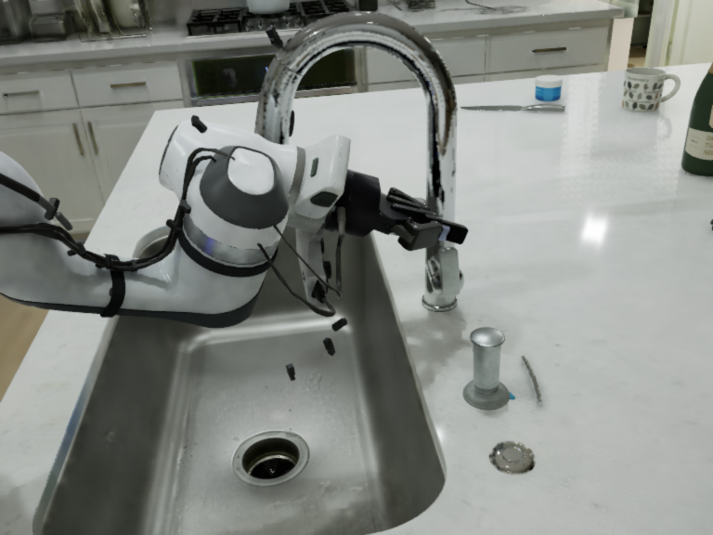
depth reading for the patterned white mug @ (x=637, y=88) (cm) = 164.2
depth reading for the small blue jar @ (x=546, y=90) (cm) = 177.7
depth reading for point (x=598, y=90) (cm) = 186.1
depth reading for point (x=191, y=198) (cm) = 63.6
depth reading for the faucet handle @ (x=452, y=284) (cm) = 85.5
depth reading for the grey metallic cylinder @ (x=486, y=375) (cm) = 74.4
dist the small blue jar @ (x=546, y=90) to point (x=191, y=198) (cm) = 137.5
